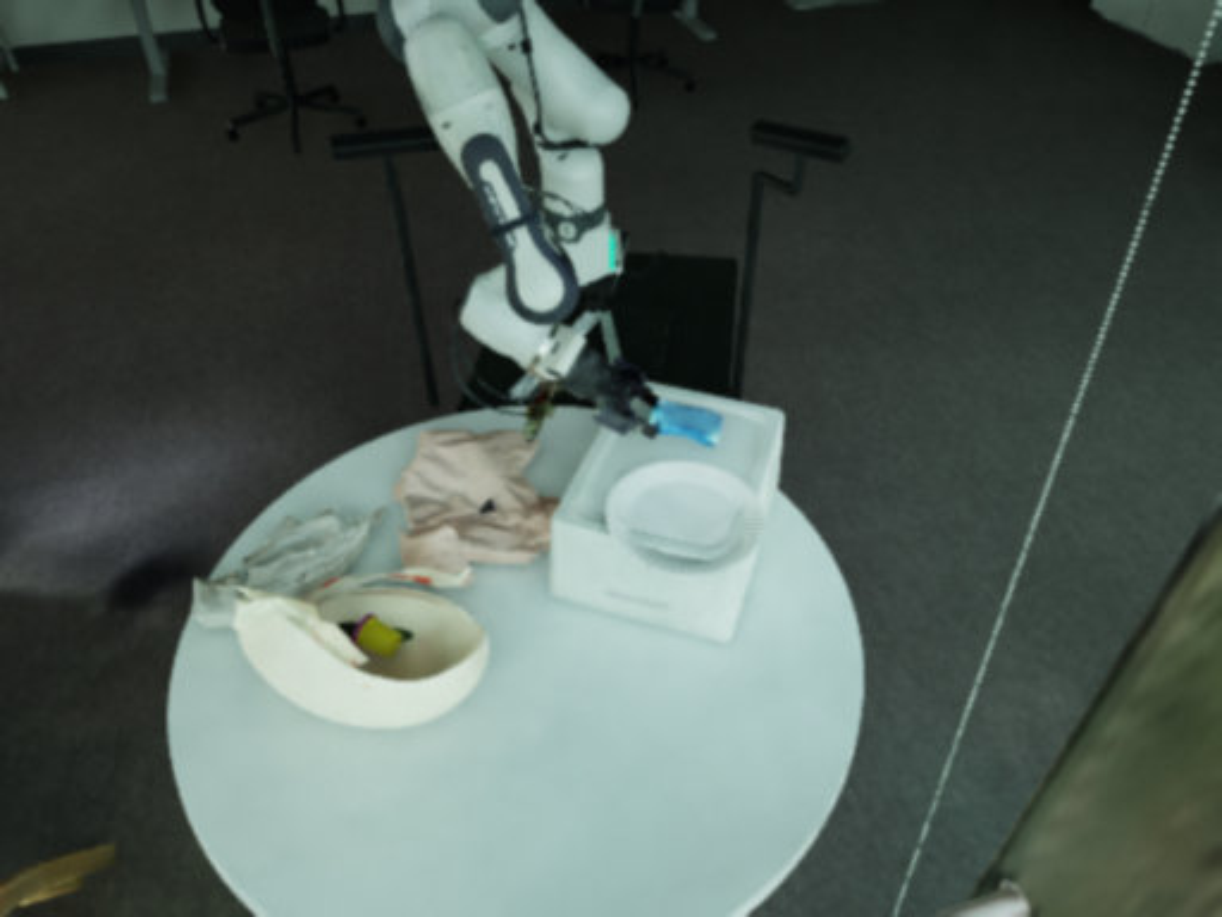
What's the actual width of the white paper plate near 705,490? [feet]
About 0.7 feet
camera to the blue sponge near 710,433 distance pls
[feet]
About 4.7 feet
